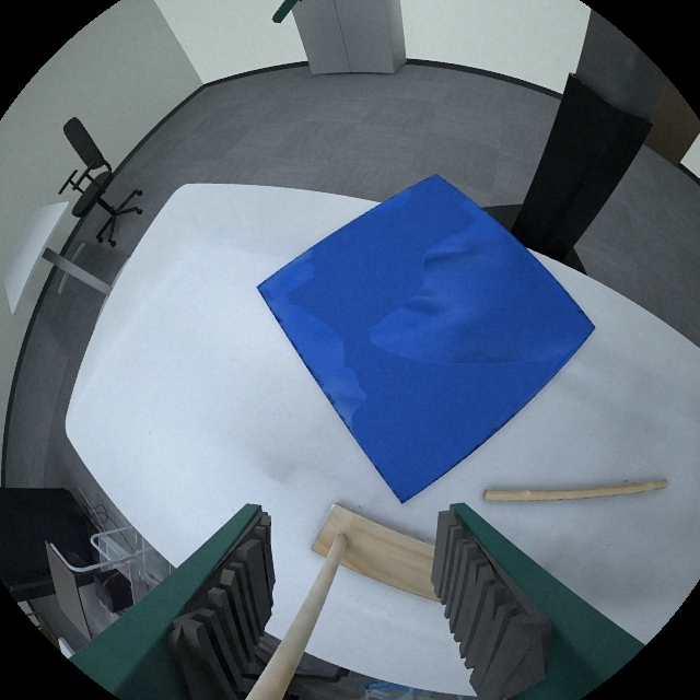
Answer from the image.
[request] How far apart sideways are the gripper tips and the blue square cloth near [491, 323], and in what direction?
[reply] Right 19.9 centimeters.
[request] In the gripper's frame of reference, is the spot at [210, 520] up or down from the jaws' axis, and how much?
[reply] Down 18.6 centimeters.
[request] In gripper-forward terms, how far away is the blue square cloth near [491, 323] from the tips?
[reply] 30.3 centimeters.
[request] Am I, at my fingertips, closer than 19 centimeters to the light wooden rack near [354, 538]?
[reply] No.
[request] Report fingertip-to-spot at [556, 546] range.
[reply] 43.0 centimeters.
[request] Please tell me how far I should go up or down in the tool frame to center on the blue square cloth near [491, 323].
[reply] Up 12.3 centimeters.
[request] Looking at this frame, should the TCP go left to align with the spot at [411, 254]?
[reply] No.
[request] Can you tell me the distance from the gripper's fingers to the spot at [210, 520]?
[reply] 44.0 centimeters.
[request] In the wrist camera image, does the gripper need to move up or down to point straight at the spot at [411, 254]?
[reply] Up.
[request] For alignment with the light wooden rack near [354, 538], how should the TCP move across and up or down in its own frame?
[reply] Right 0.5 centimeters; down 16.5 centimeters.
